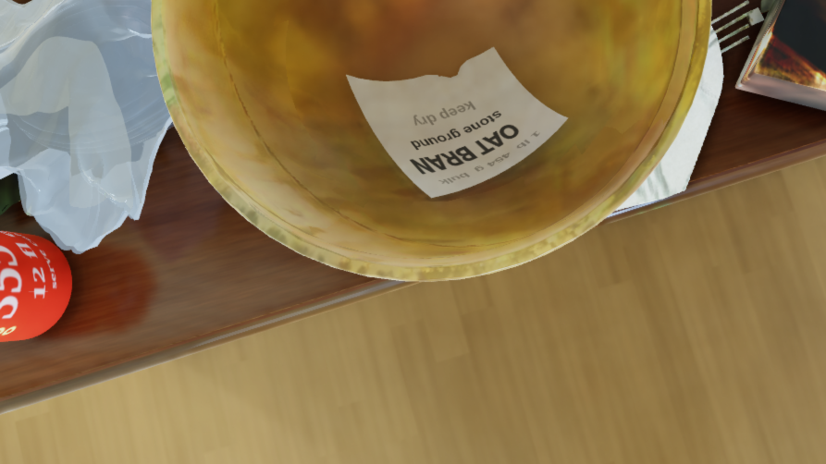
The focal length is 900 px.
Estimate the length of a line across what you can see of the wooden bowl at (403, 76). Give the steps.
Physical span ≈ 27.8 cm
Edges: (152, 42), (708, 42)
Apparent span = 708 - 152 = 556 px
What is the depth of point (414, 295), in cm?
160.3
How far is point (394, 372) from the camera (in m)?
1.58
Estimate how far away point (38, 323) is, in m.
0.54
